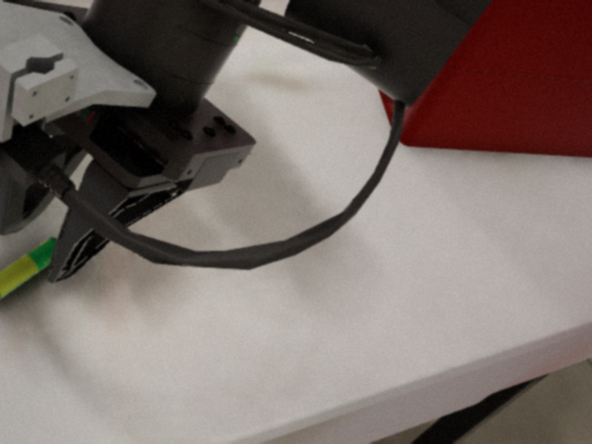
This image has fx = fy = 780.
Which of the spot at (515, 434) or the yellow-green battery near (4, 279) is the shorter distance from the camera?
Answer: yellow-green battery near (4, 279)
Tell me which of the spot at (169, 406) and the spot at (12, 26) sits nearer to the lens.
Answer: spot at (12, 26)
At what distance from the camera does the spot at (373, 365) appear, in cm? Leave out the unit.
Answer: 39.4
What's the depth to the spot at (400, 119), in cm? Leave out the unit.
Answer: 28.6
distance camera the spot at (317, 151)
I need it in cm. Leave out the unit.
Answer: 47.1
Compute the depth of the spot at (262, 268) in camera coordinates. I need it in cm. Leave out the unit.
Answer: 40.9
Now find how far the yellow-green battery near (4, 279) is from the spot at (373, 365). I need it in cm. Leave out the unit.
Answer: 18.4
